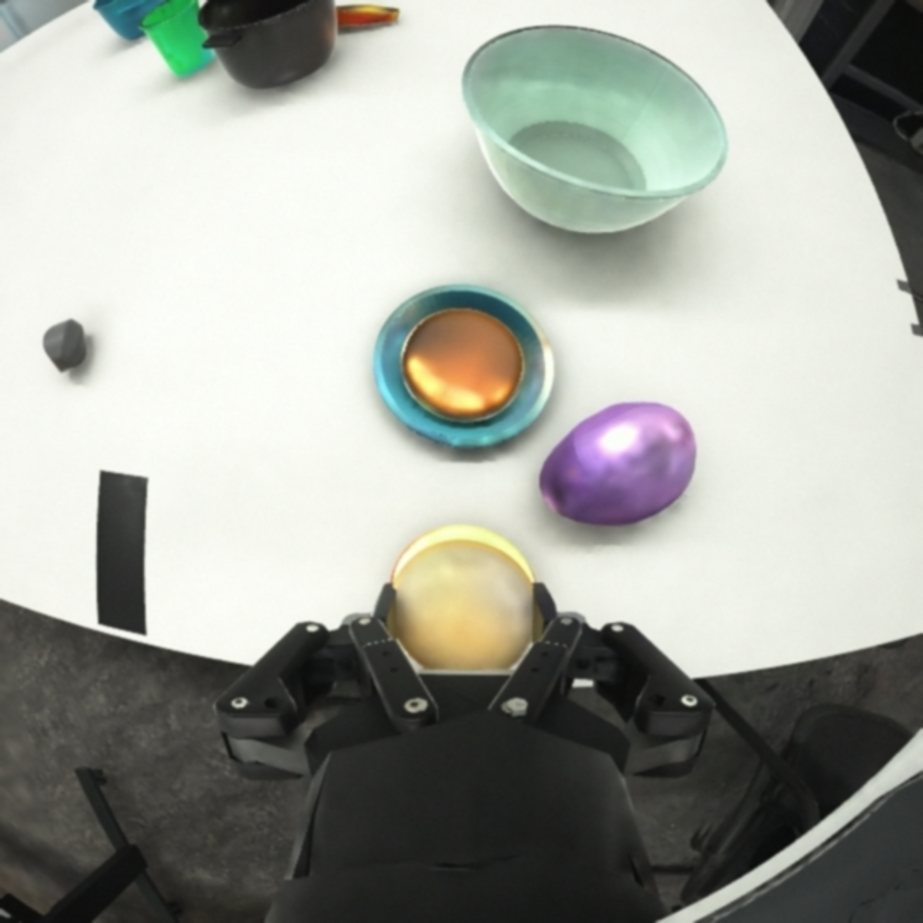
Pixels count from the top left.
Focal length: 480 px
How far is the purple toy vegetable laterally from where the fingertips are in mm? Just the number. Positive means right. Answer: 62
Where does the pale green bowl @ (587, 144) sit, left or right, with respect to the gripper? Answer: right
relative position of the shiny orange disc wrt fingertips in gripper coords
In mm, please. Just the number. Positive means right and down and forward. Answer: [10, -114, 63]
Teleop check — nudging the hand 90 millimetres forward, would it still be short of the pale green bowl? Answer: Yes
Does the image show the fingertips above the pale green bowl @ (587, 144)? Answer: No
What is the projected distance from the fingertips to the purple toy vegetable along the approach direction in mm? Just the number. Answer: 7
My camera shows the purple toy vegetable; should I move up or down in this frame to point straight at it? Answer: up
